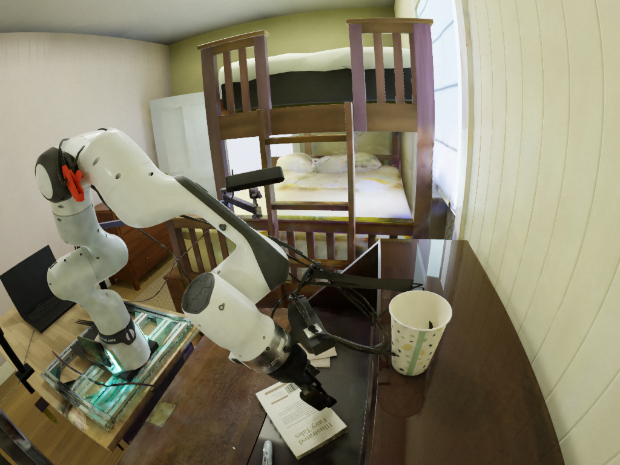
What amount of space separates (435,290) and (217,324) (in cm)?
44.6

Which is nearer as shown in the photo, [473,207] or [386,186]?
[473,207]

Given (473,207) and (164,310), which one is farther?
(164,310)

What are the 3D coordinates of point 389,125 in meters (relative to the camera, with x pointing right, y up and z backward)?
(0.331, 0.448, -1.139)

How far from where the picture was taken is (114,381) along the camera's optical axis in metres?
0.674

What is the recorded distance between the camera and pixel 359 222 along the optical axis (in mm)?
1330

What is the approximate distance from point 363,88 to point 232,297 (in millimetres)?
1040

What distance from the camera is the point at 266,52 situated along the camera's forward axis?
1125 millimetres

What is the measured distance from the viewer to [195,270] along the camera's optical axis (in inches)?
69.37

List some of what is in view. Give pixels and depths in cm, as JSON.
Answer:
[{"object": "white patterned cup", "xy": [407, 313], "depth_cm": 41.9}]

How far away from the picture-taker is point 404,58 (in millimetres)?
1049

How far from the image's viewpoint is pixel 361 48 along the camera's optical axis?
3.373ft

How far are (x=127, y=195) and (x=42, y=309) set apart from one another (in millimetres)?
1271

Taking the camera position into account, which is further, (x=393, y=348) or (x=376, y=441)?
(x=393, y=348)

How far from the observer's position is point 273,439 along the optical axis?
20.66 inches

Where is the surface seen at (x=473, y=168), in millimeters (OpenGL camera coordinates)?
(497, 195, -776)

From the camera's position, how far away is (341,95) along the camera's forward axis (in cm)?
119.0

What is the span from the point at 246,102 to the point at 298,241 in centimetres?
73.1
